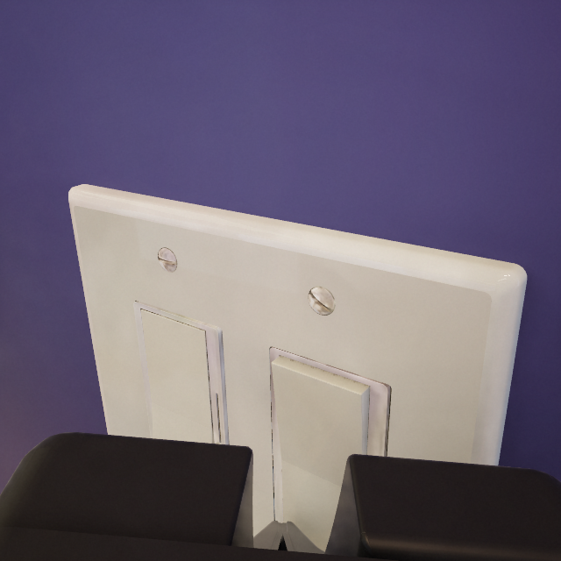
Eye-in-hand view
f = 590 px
The depth of the surface at (204,237) is 14 centimeters.
The depth of the surface at (247,311) is 14 centimeters.
The depth of the surface at (451,141) is 11 centimeters.
The depth of the surface at (296,159) is 13 centimeters.
The depth of the surface at (272,118) is 13 centimeters.
